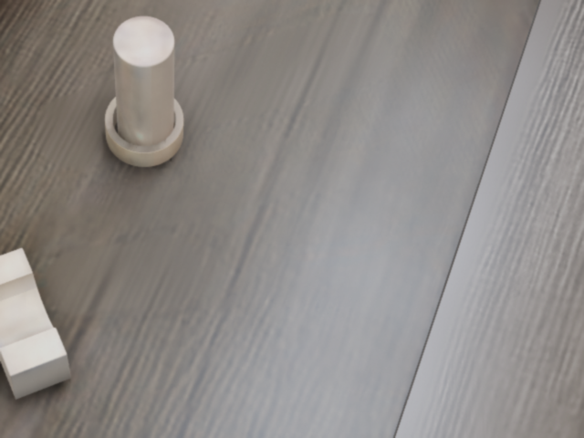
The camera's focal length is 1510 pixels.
(1) depth check: the surface at <222, 228> beyond the surface at <516, 426>?
Solution: Yes.
(2) Does the surface at <245, 202> lie beyond 60 inches of the camera?
Solution: No.
(3) farther from camera: the surface at <459, 381> or the tall cream cylinder at pixel <147, 109>?
Solution: I'd go with the tall cream cylinder at pixel <147, 109>.
(4) Quick one: depth of the surface at <330, 257> in inches?
Solution: It's 30.5 inches away.
(5) Estimate how far from the lens the surface at <286, 191> is. Report lengths in inches.
Solution: Roughly 31.2 inches from the viewpoint.
(6) How far away from the viewer does the surface at <342, 381> sit in inches?
Solution: Looks like 29.3 inches.
